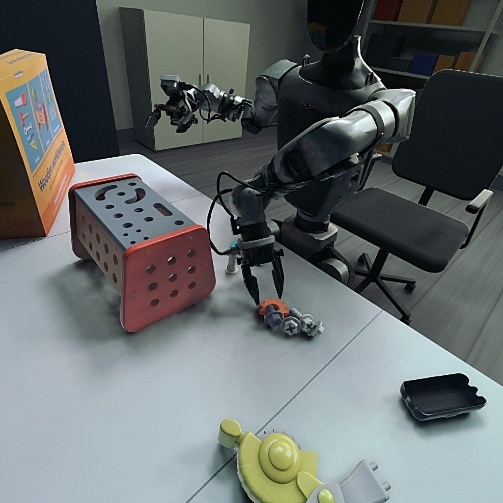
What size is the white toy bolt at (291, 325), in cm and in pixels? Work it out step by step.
True span: about 3.3 cm
Edge pixels: (280, 325), (300, 325)
Span in pixels = 300 - 280 = 20 px
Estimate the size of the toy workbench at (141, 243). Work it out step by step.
True span: about 29.1 cm
Edge pixels: (98, 179), (184, 307)
Span in pixels = sqrt((184 - 98)^2 + (307 - 179)^2) = 154 px
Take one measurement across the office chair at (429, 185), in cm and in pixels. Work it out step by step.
True span: about 54.2 cm
Edge pixels: (392, 158), (479, 221)
Span in pixels = sqrt((479 - 392)^2 + (221 - 158)^2) = 107 px
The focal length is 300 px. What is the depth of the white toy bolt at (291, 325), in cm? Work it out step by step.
Depth = focal length * true span / span in pixels = 300 * 3.3 / 20 = 49.5 cm
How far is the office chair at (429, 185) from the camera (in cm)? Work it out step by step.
Depth = focal length * true span / span in pixels = 300 * 54.2 / 107 = 152.0 cm
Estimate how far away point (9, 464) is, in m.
0.339
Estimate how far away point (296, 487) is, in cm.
32.0
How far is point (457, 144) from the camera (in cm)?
143.4
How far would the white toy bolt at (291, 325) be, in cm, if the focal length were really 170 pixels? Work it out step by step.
Depth = focal length * true span / span in pixels = 170 * 3.3 / 20 = 28.1 cm
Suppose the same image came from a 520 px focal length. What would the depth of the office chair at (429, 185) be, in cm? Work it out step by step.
Depth = focal length * true span / span in pixels = 520 * 54.2 / 107 = 263.4 cm
